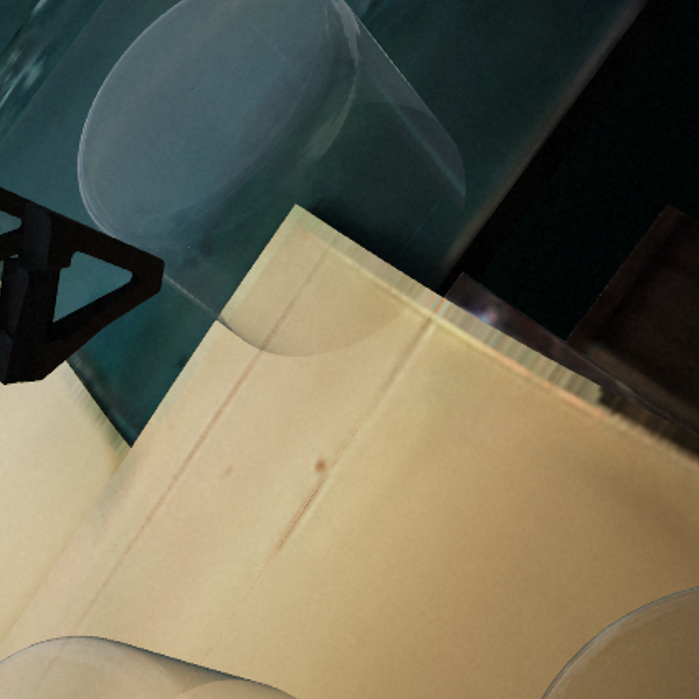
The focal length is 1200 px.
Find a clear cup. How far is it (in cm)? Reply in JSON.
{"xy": [218, 111], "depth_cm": 55.0}
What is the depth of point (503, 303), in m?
0.567
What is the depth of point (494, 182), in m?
0.612
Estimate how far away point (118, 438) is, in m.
0.679
